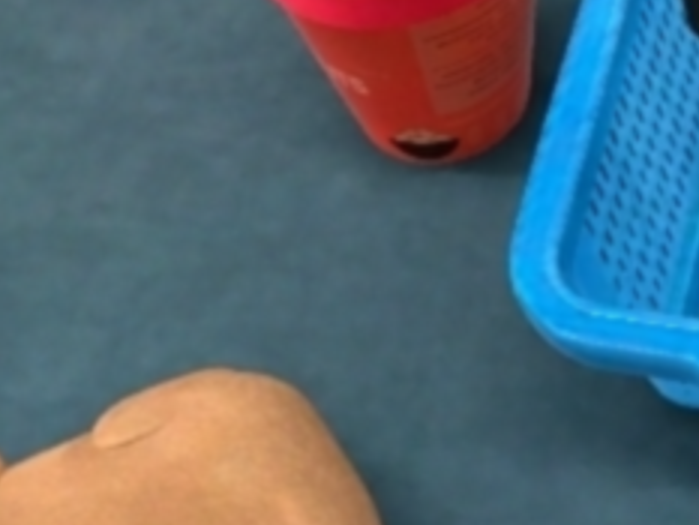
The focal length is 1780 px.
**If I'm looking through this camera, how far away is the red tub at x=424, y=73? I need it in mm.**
670 mm

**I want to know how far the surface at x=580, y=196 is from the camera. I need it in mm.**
585 mm

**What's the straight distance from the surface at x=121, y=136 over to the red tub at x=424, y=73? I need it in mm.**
168 mm

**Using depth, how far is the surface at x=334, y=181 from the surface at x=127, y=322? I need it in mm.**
103 mm

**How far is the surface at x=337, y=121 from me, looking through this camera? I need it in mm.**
759 mm

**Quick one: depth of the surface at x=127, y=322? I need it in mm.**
721 mm

